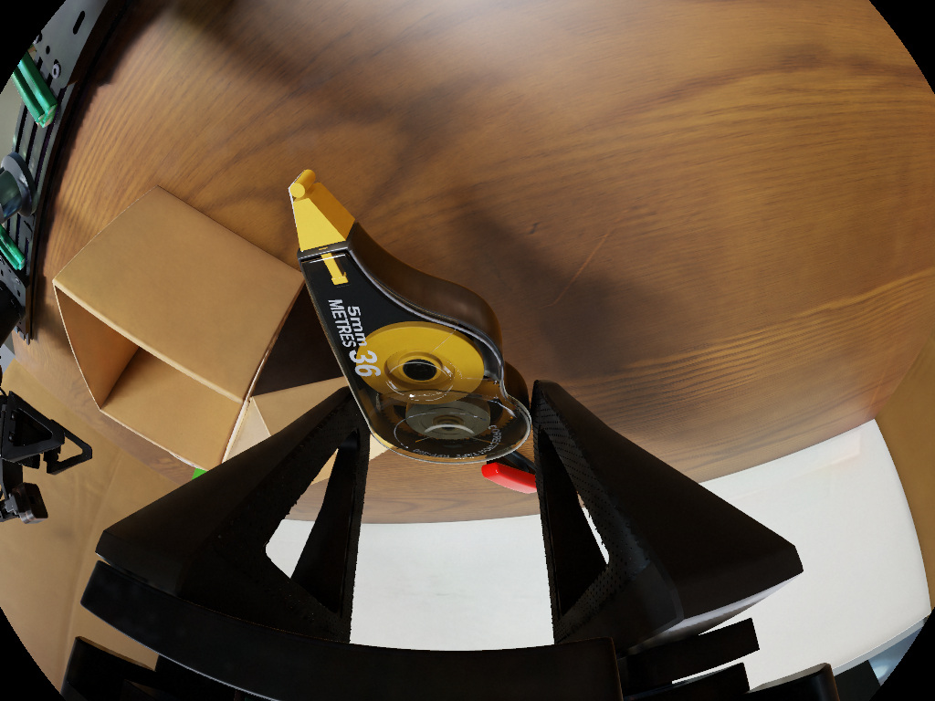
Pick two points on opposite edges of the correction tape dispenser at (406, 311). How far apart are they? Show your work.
Actual size: about 3.0 cm
Opposite edges: (330, 346), (463, 286)
Size in pixels = sqrt((463 - 330)^2 + (346 - 286)^2) = 146 px
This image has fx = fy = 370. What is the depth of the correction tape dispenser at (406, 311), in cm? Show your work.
Depth = focal length * actual size / size in pixels = 370 * 3.0 / 146 = 7.6 cm
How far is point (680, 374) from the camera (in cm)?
27.2
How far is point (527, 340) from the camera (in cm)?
25.5
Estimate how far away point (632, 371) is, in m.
0.273
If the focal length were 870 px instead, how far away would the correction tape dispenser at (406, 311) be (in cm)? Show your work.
Depth = focal length * actual size / size in pixels = 870 * 3.0 / 146 = 17.9 cm
